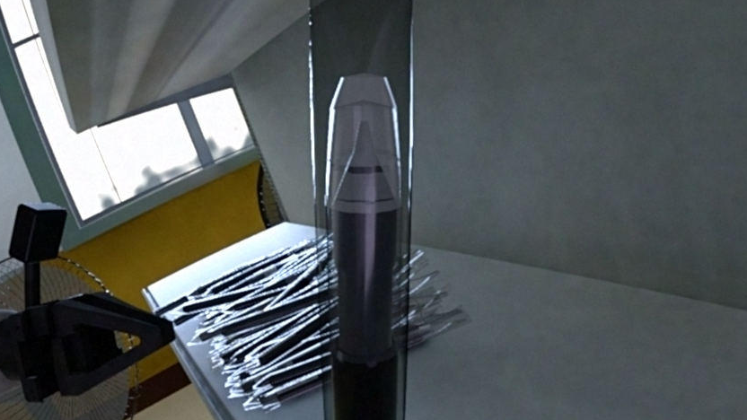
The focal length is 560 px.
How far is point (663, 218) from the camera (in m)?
0.318
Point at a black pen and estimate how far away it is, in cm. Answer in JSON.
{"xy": [354, 180], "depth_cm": 5.8}
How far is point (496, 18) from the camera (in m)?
0.355
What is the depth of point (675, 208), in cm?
30.6
